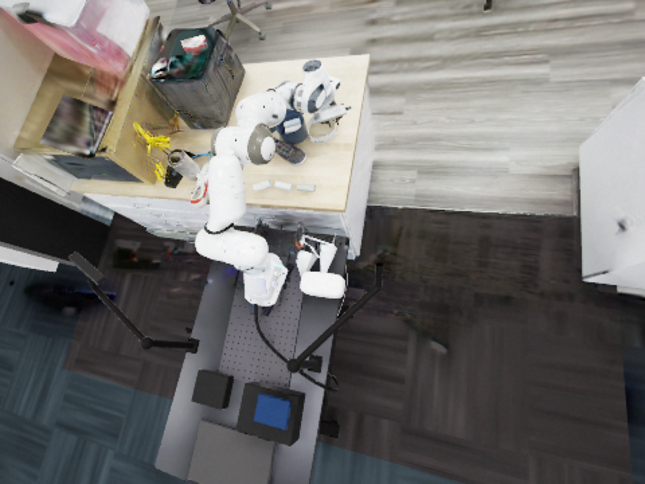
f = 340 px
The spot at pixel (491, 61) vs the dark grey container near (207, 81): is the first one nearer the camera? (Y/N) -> N
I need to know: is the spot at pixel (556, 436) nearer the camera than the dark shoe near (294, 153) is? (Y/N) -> N
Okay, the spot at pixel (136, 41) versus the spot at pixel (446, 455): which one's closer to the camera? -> the spot at pixel (136, 41)
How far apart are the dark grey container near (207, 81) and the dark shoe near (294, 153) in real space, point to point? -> 50 cm
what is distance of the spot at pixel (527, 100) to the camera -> 236 cm
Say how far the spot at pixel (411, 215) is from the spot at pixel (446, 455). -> 135 cm
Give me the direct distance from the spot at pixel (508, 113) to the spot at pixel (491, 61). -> 45 cm
